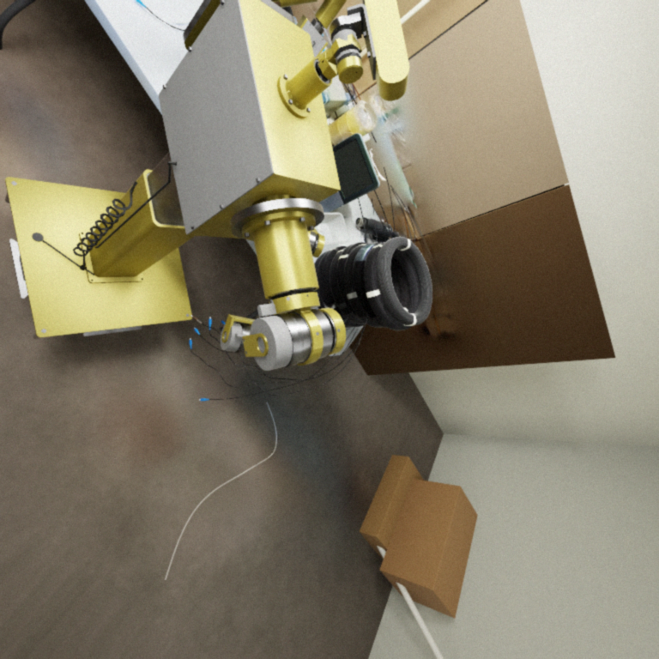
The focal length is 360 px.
Question: Could you check which is nearer to the camera, the surface at x=221, y=368 or the surface at x=490, y=88?
Answer: The nearer one is the surface at x=490, y=88.

Question: need distance the surface at x=159, y=220 to the surface at x=221, y=368
A rough figure will do.
Answer: Best guess: 1.1 m.

Question: Report the depth value at the surface at x=143, y=532. A rough figure will do.
Answer: Approximately 1.5 m.

Question: Is the surface at x=159, y=220 located more distant from the camera compared to the surface at x=571, y=269?
Answer: no

Question: dist the surface at x=556, y=18 to the surface at x=143, y=532? A rough figure will do.
Answer: It's about 2.7 m.

Question: How far does the camera sit from the surface at x=261, y=158? A rough figure will do.
Answer: About 0.6 m from the camera.

